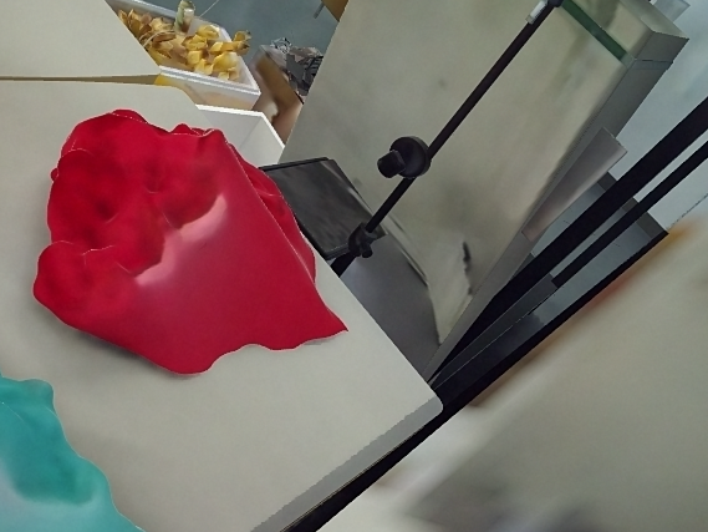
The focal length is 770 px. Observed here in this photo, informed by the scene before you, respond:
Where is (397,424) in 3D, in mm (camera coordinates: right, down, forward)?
(36, 132, 640)

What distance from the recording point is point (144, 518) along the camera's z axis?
0.452m

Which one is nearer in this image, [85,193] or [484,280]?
[85,193]

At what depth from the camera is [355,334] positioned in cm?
68.7

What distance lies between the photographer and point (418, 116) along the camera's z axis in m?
1.214

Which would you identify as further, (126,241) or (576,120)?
(576,120)

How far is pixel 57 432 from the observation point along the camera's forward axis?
0.400 metres

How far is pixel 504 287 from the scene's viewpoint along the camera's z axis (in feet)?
4.770

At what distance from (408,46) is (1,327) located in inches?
33.04

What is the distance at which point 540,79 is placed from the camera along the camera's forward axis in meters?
1.055

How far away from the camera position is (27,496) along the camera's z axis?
369 millimetres

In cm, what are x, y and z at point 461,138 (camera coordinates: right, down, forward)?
(16.4, -19.5, 118.1)

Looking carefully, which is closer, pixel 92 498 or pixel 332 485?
pixel 92 498

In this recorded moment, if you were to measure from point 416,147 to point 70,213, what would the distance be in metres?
0.589

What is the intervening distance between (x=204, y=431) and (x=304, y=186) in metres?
0.677

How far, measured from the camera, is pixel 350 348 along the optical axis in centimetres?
67.0

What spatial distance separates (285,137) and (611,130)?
119.7cm
